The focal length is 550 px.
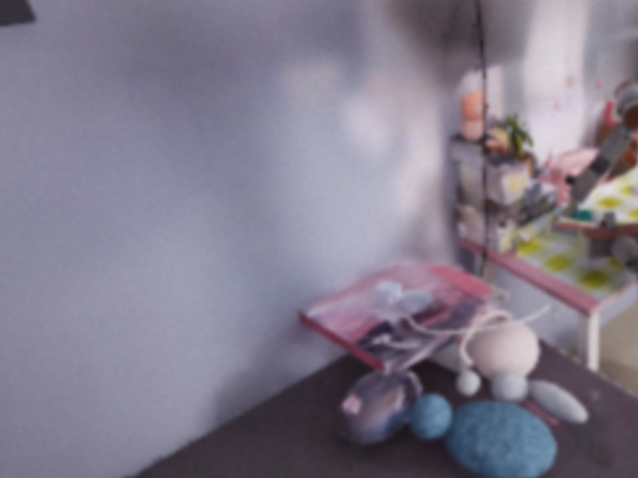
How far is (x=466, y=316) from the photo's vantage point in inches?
42.08

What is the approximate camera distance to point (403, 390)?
39.53 inches

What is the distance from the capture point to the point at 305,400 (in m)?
1.212

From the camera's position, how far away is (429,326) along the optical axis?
1.071 m

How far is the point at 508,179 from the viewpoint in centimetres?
116.5

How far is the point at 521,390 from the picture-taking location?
0.962 metres

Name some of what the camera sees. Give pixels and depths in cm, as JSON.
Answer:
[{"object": "pale pink ball", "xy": [523, 353], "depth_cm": 101.1}]

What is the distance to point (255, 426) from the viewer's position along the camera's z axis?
1.189 metres
